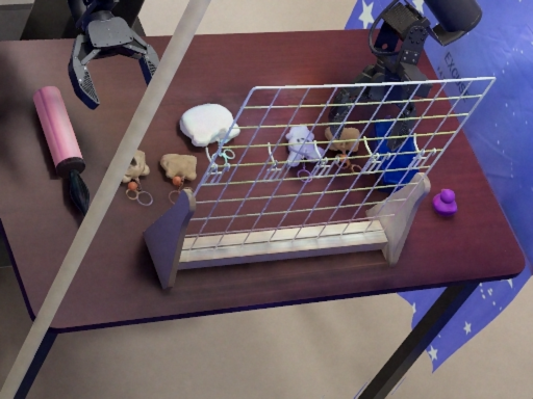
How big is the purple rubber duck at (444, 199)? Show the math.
True size ≈ 5.0 cm
Edges: (444, 189), (444, 215)
Size in pixels = 215 - 189 = 26 px
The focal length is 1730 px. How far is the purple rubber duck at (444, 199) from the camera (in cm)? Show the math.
Depth = focal length × true size / size in pixels = 1730 × 5.0 / 26 = 332.7 cm
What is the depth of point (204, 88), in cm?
321.7
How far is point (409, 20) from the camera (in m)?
2.971
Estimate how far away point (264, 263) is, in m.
3.026
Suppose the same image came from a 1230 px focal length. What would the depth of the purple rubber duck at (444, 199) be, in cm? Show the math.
Depth = focal length × true size / size in pixels = 1230 × 5.0 / 26 = 236.5 cm
